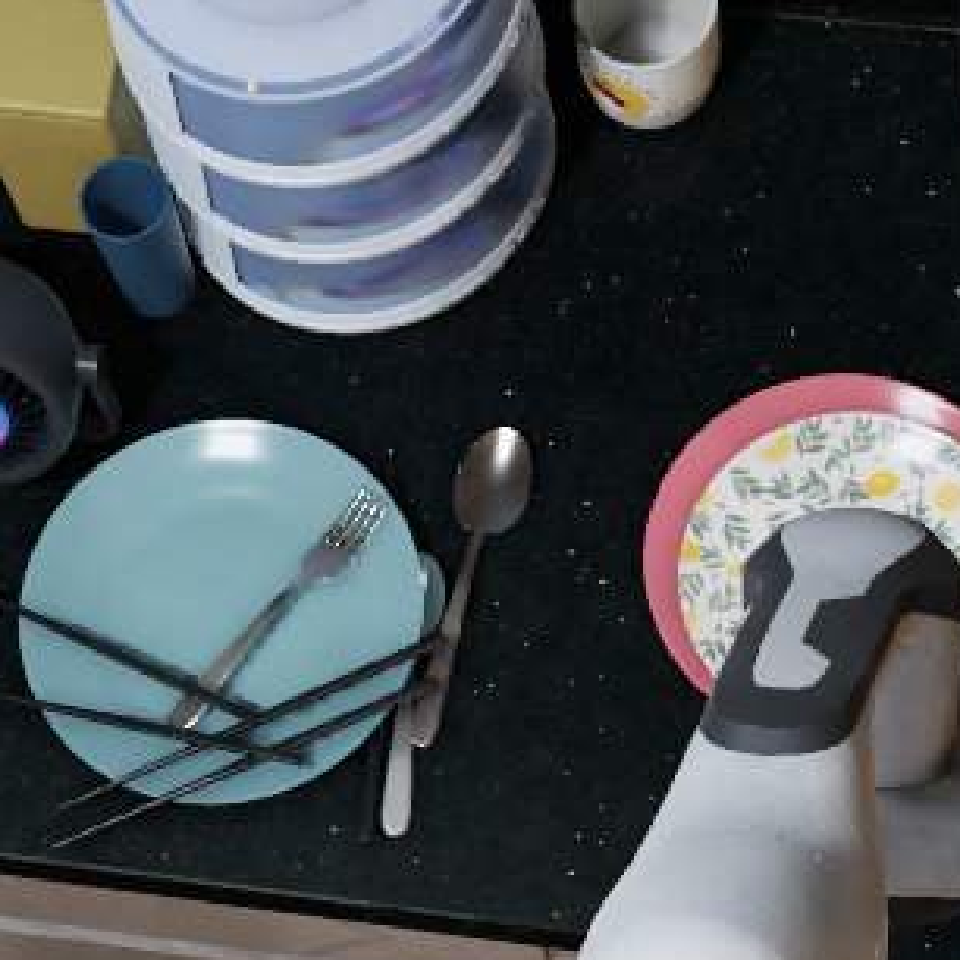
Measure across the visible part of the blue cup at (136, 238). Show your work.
Real size: about 4.9 cm
Edge pixels: (103, 255), (178, 218)
Size in the image = sqrt((178 - 103)^2 + (255 - 218)^2) = 84 px
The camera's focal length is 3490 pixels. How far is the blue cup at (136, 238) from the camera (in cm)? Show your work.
Depth = focal length * real size / size in the image = 3490 * 4.9 / 84 = 203.6 cm
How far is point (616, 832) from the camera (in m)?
1.97
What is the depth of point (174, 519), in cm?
205.7
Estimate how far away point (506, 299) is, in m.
2.08
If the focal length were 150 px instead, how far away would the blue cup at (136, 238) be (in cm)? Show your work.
Depth = focal length * real size / size in the image = 150 * 4.9 / 84 = 8.8 cm
